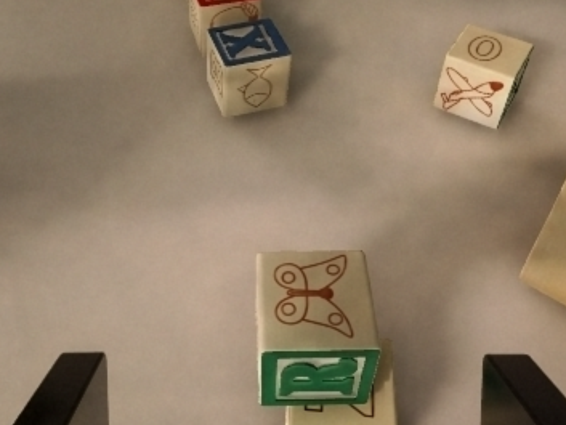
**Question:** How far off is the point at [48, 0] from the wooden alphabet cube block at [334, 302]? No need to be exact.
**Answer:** 0.27 metres

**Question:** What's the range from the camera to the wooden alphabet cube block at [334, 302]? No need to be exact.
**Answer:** 0.18 metres

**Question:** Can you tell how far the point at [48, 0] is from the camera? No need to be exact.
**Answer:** 0.37 metres

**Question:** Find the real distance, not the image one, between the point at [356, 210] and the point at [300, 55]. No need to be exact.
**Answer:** 0.10 metres

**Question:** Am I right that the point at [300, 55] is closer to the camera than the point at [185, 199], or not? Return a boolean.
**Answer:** False

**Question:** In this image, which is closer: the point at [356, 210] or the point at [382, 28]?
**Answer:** The point at [356, 210]

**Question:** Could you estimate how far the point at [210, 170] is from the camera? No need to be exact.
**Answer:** 0.29 metres

